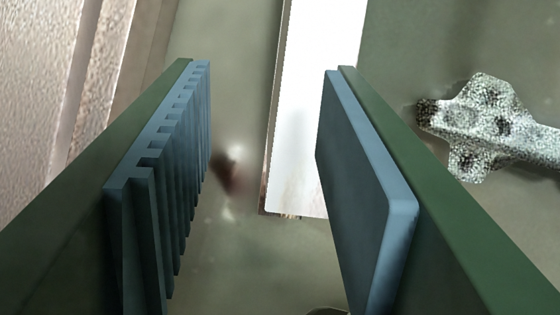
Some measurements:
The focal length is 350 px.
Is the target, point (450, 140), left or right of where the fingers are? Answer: right
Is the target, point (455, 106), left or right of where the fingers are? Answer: right
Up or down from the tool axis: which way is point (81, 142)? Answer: down
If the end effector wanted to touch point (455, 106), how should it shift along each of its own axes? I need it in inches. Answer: right 3.0, then down 0.9, then forward 2.2
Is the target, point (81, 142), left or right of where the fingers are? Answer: left
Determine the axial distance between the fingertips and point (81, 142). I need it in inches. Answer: 0.8
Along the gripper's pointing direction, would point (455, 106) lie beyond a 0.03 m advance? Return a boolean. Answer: True
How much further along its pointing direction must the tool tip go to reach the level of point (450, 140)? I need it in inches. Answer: 2.0
